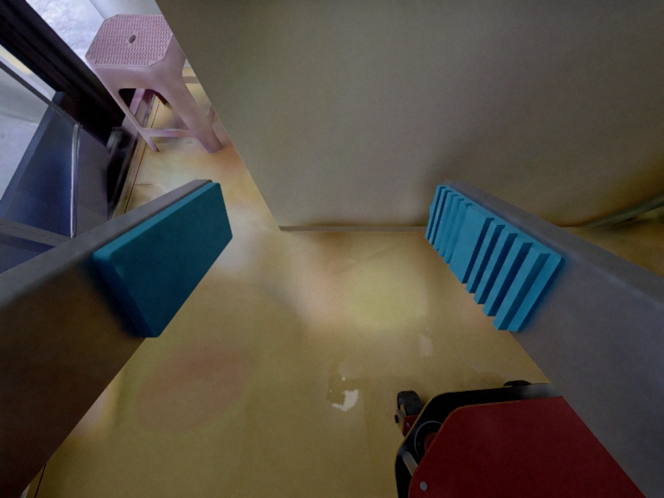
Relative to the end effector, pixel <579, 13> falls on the right.
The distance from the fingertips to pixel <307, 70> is 13 inches.
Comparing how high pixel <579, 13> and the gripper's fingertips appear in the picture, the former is higher.
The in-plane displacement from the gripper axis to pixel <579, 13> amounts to 11 inches to the right and 5 inches up.
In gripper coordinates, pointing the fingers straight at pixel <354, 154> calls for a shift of 2 inches to the right and 2 inches down.
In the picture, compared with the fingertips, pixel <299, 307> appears lower.
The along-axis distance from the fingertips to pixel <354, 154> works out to 17 inches.
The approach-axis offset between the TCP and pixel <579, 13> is 11 inches.
